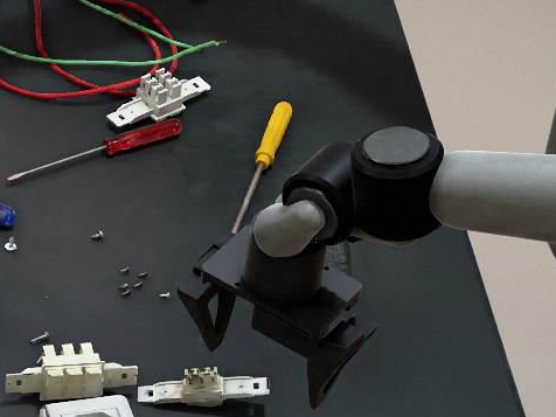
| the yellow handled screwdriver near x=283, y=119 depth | 2.64 m |
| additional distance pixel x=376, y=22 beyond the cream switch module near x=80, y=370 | 0.44 m |
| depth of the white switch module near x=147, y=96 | 2.64 m |
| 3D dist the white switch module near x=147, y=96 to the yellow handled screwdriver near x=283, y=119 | 0.12 m |
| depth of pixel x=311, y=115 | 2.68 m |
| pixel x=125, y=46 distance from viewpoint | 2.72 m |
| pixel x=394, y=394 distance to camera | 2.43 m |
